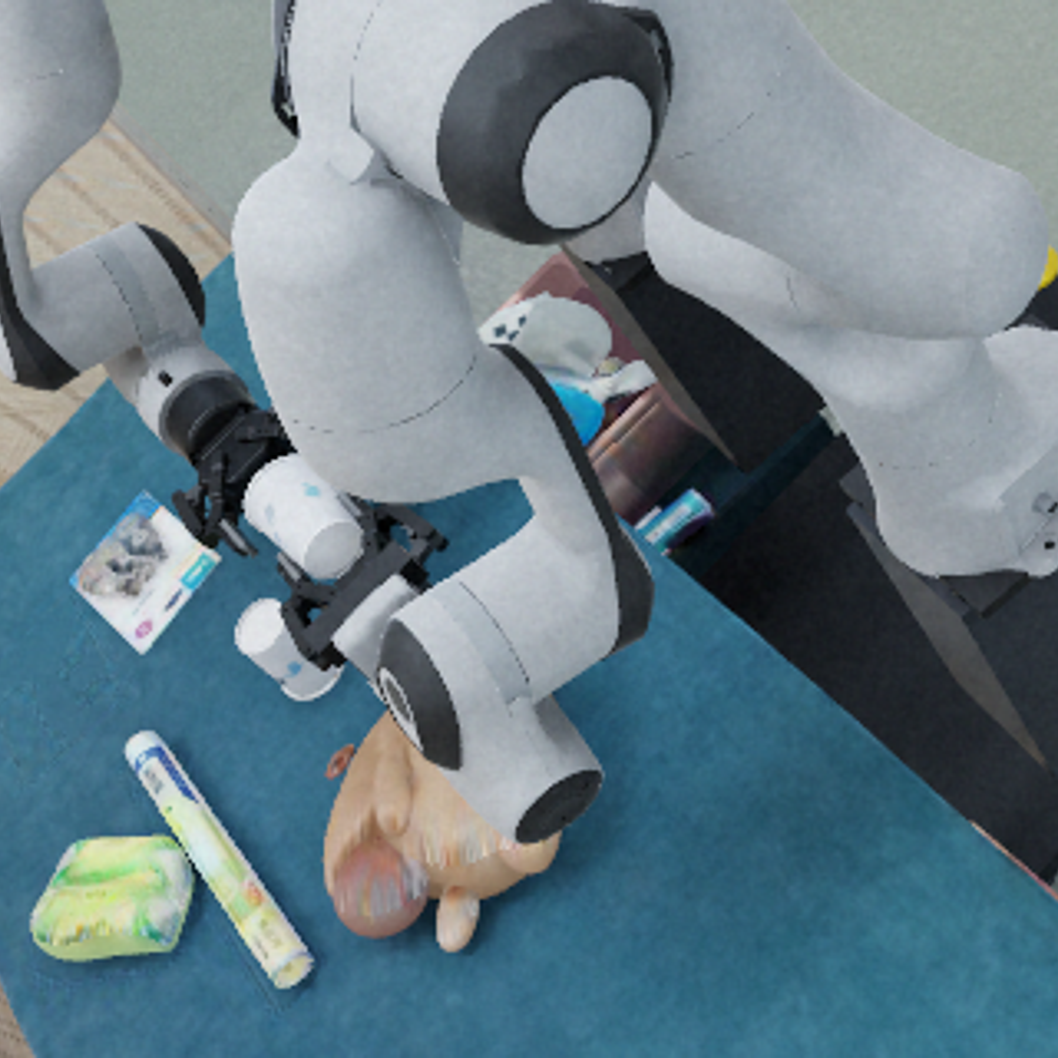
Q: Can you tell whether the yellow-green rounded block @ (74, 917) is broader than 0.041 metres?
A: Yes.
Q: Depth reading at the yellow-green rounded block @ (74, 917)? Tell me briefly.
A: The camera is separated from the yellow-green rounded block @ (74, 917) by 1.36 metres.
